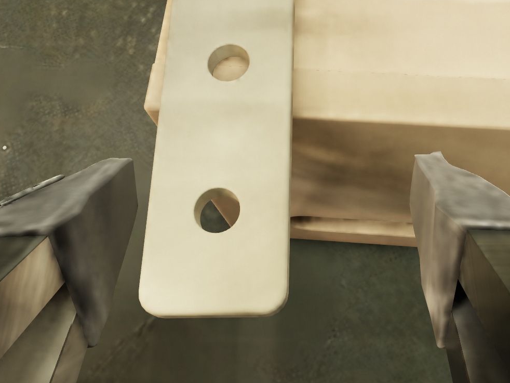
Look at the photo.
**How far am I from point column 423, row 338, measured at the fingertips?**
16.8 cm

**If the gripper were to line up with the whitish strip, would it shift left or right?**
Left

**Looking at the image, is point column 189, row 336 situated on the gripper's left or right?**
Left

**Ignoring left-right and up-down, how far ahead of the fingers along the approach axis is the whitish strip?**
3.1 cm

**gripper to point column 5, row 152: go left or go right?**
Left

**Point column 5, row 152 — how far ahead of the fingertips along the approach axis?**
14.2 cm

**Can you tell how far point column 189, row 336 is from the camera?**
25.7 cm

